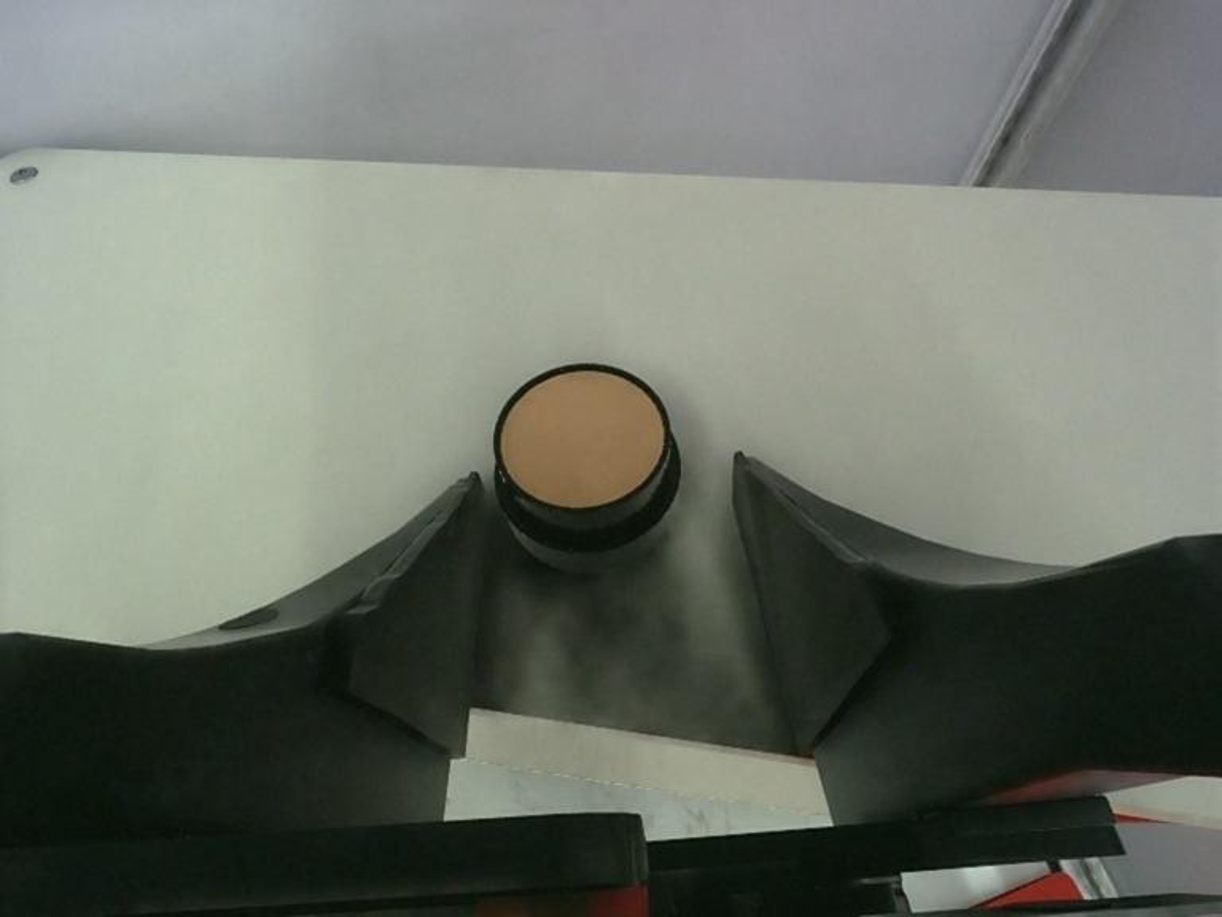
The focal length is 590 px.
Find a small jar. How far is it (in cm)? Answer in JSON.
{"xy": [586, 503], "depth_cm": 12.5}
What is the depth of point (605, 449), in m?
0.13
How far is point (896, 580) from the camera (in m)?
0.07
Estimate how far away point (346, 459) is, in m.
0.17
